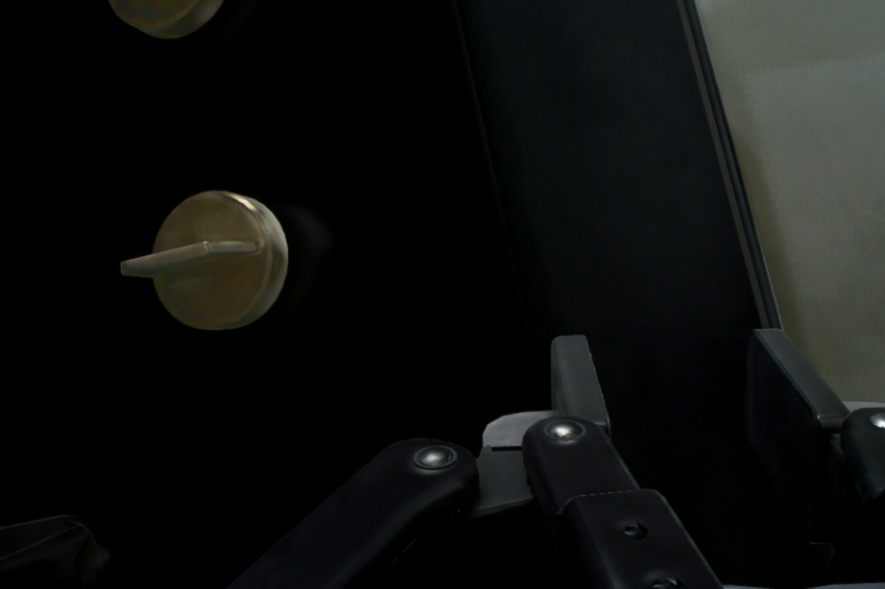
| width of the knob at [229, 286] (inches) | 1.6 |
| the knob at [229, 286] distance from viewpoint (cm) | 25.3 |
